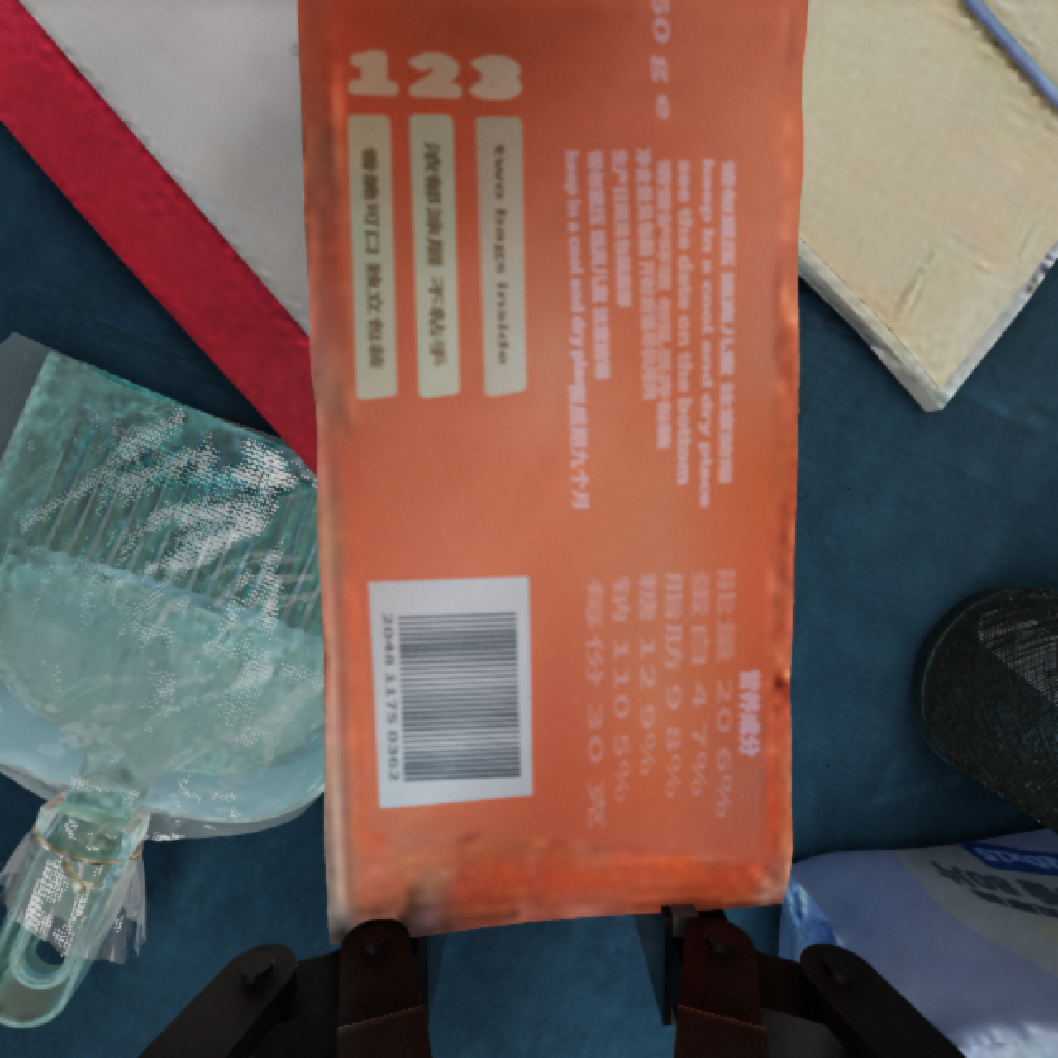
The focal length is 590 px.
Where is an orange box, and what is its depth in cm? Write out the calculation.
Pixel: (544, 757)
Endpoints: (317, 471), (796, 471)
Span in the image = 796 - 317 = 479 px
Real span ≈ 8.6 cm
Distance from the camera = focal length * real span / span in the image = 590 * 8.6 / 479 = 10.6 cm
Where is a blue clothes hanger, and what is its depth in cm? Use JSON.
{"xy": [1050, 90], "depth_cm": 21.0}
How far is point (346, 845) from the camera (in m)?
0.11
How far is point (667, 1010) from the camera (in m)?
0.11
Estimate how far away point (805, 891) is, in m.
0.23
